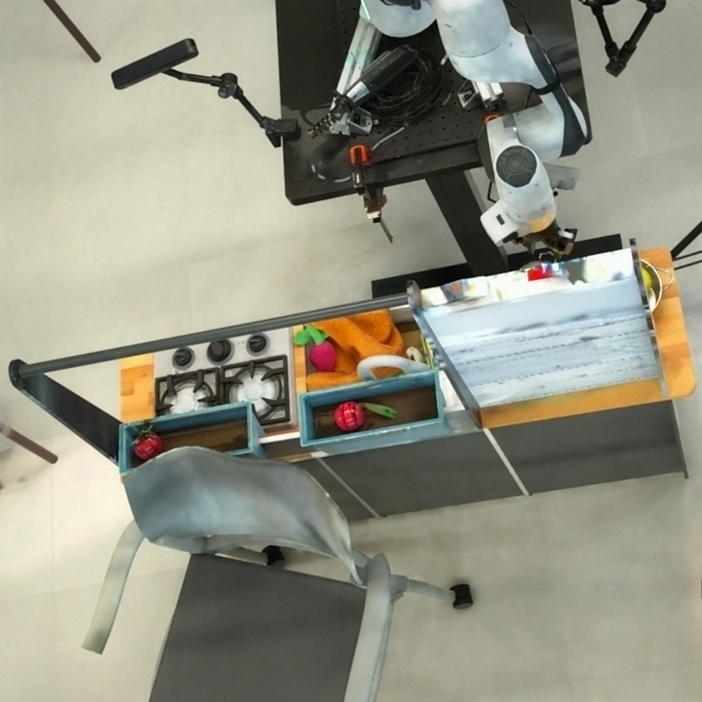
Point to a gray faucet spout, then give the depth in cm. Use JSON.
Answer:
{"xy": [366, 375], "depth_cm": 237.8}

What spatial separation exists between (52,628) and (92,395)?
594mm

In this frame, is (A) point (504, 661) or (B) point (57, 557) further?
(B) point (57, 557)

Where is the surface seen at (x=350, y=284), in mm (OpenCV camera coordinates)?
(-1, -164, 3312)

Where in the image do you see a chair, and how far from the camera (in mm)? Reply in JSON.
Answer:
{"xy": [223, 621], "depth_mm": 2595}

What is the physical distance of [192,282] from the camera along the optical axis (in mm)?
3449

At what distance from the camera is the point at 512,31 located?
6.925 ft

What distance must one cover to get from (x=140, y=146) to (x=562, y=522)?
1.583m

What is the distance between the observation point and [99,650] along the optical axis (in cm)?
243.6

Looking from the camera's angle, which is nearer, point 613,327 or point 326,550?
point 613,327

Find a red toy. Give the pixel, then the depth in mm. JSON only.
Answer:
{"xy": [354, 414], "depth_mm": 2365}

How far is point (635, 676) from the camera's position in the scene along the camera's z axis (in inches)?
109.20

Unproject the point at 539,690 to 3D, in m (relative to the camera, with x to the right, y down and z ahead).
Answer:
(0.398, 0.719, 2.820)

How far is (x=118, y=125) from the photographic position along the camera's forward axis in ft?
12.178

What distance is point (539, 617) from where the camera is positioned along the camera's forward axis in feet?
9.436

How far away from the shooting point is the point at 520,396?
7.995ft

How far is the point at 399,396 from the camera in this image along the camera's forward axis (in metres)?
2.388

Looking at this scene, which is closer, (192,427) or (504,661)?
(192,427)

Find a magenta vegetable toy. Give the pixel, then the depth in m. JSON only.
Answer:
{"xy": [325, 355], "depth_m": 2.615}

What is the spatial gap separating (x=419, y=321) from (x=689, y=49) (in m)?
1.588

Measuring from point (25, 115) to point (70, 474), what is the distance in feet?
3.673
